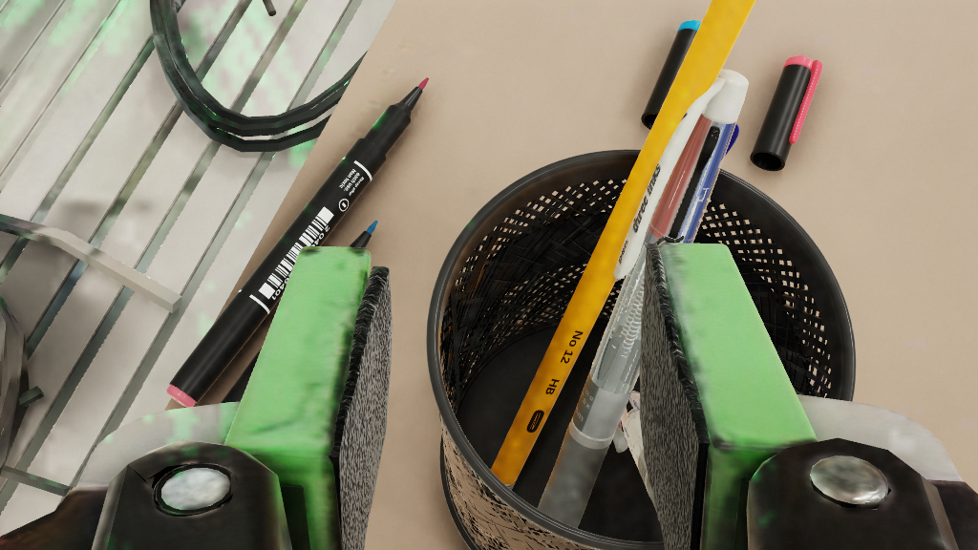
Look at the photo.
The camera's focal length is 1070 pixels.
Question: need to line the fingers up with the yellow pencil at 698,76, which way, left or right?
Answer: right

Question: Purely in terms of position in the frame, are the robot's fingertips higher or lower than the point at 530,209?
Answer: lower

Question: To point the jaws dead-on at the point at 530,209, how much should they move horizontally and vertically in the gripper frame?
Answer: 0.6 cm to the right, 3.1 cm down

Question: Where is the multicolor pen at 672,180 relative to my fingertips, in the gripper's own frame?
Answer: 3.4 cm to the right, 2.0 cm down, 9.9 cm forward

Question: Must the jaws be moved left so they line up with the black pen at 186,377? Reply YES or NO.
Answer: YES

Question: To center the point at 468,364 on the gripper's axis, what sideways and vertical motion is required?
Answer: 0.8 cm to the left, 8.9 cm down

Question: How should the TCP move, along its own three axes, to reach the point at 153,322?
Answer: 14.8 cm to the left, 16.4 cm down, 30.4 cm forward

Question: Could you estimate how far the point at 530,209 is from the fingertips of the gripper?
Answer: ~11.6 cm

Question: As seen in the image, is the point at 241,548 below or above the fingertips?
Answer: below

